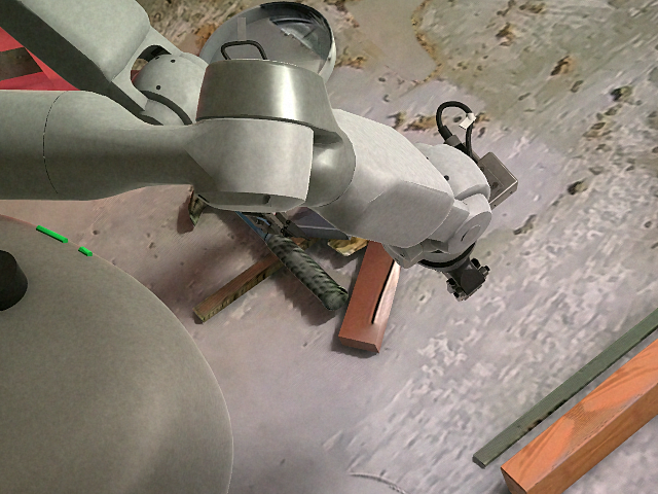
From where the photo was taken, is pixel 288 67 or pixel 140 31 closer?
pixel 288 67

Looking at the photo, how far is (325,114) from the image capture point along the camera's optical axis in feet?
6.165

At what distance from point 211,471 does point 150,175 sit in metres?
0.679

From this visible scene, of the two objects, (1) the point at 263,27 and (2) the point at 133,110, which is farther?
(1) the point at 263,27

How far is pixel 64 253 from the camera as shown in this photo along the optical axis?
8.362ft

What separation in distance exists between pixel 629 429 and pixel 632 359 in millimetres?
72

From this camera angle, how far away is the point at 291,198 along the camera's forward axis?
1839mm

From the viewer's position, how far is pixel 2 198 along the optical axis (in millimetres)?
1950

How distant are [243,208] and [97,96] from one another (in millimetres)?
155

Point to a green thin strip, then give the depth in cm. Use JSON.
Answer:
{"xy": [534, 419], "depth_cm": 255.6}

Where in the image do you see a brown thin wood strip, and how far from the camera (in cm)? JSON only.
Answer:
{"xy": [266, 261], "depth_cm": 278.8}

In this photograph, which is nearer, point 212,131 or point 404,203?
point 212,131

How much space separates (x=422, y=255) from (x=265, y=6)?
33.70 inches

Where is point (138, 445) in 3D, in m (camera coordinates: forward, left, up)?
(2.385, 0.188, -0.195)

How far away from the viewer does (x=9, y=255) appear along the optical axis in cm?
251.1

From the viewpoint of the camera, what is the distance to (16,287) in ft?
8.199

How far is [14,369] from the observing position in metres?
2.448

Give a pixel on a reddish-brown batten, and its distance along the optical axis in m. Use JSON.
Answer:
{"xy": [362, 328], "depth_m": 2.676}

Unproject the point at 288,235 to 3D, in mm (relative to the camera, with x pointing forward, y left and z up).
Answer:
(2733, 46, 13)

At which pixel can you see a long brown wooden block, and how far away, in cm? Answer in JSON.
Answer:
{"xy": [541, 456], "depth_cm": 247.3}

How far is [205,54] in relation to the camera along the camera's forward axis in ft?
9.862
